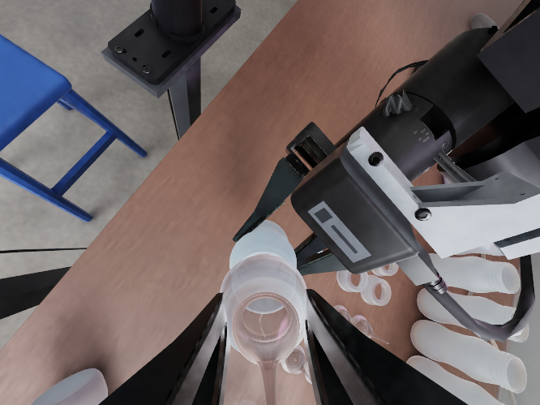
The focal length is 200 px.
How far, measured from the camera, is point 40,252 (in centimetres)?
72.3

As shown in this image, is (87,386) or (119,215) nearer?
(87,386)

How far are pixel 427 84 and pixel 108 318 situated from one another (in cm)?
33.9

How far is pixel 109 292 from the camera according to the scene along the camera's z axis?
0.20 m

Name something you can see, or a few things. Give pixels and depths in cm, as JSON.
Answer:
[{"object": "white bottle", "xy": [498, 372], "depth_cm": 23.7}, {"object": "white collar ring", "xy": [368, 296], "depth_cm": 29.9}]

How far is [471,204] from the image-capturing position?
6.4cm

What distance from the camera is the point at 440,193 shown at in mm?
79

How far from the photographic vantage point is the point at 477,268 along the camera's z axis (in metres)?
0.28

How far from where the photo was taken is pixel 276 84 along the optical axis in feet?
1.10

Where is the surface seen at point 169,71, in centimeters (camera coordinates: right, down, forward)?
(-13.9, -17.6, 27.2)

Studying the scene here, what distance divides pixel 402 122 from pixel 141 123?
113.0cm

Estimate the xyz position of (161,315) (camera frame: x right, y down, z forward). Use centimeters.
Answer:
(-12.6, 13.0, 21.7)

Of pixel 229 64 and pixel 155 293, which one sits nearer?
pixel 155 293

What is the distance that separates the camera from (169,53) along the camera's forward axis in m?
0.27

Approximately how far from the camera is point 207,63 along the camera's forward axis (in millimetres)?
1131

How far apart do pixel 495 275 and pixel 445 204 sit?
31.3 centimetres

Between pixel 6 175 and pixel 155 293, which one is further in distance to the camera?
pixel 6 175

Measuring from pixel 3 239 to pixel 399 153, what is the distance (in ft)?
4.08
